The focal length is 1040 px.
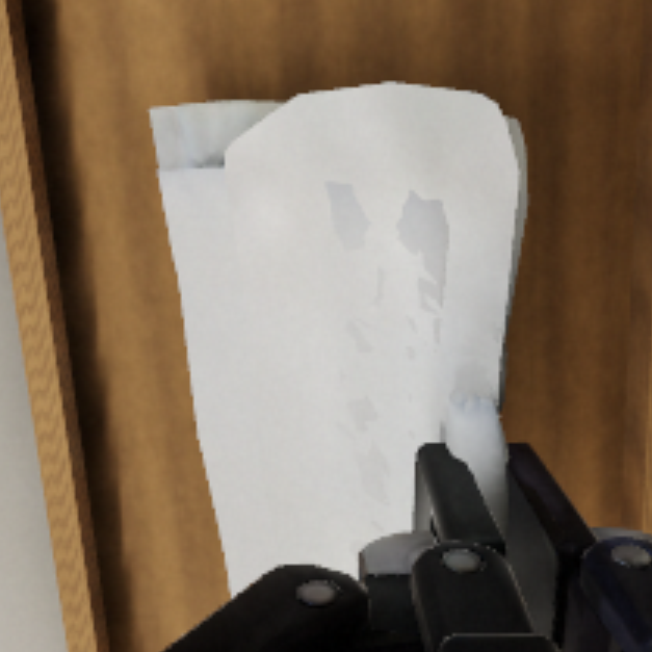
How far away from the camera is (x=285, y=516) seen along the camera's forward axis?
0.759 feet

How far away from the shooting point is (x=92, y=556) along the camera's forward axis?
0.290 metres

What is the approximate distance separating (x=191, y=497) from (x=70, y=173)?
0.314 ft

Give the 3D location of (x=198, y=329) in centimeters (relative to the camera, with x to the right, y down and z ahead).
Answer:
(-3.0, 0.1, 24.4)

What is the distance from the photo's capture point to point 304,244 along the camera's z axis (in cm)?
20.2

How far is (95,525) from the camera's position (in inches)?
11.59

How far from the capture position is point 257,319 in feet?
0.728

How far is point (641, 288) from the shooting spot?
0.278m

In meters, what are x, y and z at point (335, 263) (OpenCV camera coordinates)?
(0.002, -0.012, 0.196)

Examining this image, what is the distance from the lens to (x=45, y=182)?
26.7 cm

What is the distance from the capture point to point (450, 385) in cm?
16.7
